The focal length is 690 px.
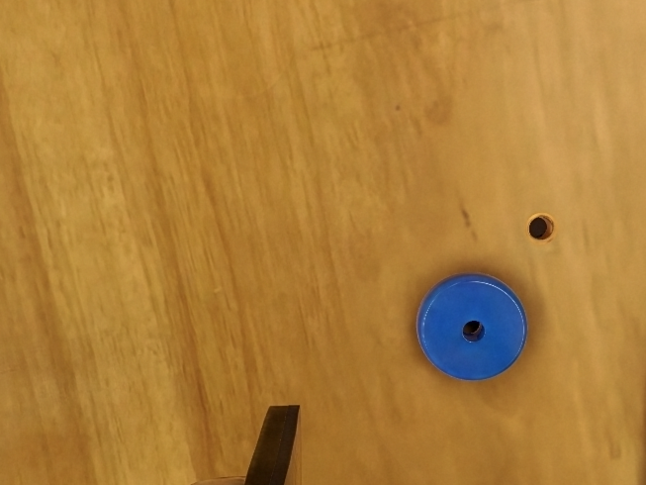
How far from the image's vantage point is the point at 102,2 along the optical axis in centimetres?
24.1

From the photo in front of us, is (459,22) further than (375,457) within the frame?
No

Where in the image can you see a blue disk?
(505,312)

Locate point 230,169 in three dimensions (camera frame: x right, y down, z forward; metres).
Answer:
(-0.033, -0.026, 0.248)

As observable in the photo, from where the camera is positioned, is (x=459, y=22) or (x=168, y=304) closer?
(x=459, y=22)

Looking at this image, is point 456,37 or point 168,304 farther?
point 168,304

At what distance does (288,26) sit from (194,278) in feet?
0.319

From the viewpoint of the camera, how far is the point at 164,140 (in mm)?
248

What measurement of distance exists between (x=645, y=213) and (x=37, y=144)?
219 millimetres

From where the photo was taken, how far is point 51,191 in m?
0.254

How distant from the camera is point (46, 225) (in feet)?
0.842

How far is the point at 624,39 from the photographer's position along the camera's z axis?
0.758 feet

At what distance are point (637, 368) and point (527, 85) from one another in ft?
0.360

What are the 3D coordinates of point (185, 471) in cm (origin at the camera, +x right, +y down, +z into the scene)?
(-5.2, 8.7, 27.1)

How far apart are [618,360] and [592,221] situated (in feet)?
0.171

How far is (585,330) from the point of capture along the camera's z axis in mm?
250

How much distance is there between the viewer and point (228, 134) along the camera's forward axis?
24.6 centimetres

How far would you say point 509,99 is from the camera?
0.237 metres
